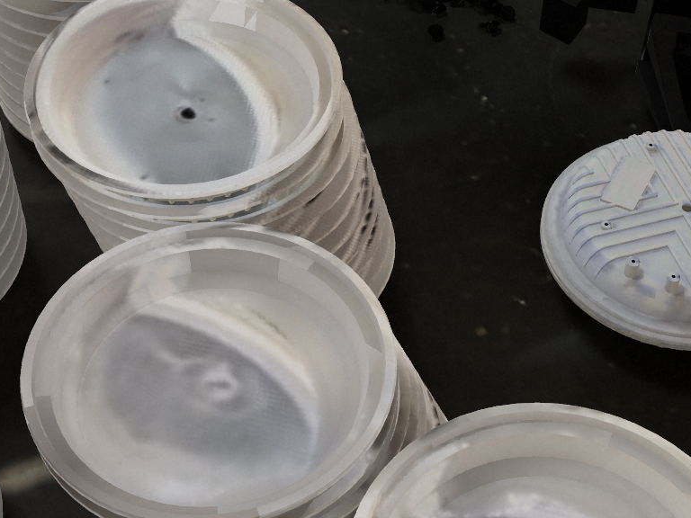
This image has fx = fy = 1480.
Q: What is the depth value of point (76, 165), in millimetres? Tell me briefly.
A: About 745 mm.
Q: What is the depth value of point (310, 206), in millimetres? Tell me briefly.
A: About 788 mm.
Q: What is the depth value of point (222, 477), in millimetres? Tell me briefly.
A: About 656 mm.
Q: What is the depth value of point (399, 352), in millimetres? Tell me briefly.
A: About 708 mm.
